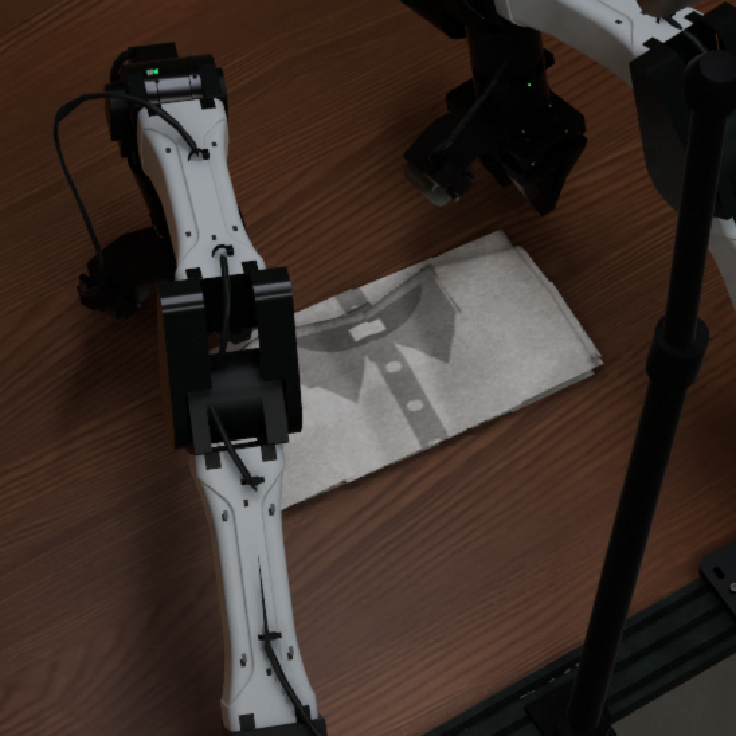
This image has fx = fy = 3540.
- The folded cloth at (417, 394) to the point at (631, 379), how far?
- ~0.18 m.
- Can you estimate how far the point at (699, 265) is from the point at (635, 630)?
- ~0.67 m.
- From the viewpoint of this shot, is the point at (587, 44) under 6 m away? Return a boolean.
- True
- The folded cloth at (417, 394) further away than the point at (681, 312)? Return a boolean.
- True
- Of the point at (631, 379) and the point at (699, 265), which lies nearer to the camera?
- The point at (699, 265).
